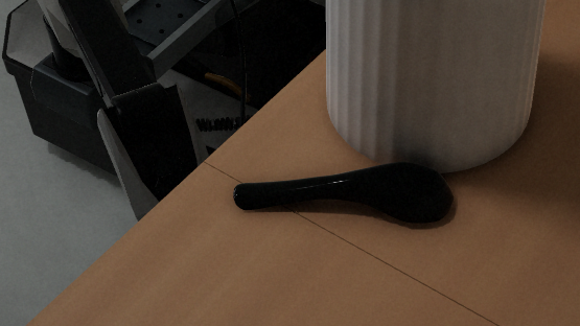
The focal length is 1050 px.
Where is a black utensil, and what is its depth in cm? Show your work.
Position in the image: (391, 181)
Opposite edges: (274, 181), (453, 195)
Apparent size = sqrt((453 - 274)**2 + (195 - 181)**2) = 180 px
Physical size ~ 12.2 cm
Distance = focal length * physical size / apparent size = 1050 * 12.2 / 180 = 71.2 cm
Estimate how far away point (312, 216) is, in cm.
71.3
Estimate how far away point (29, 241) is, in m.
1.712
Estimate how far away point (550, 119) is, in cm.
77.0
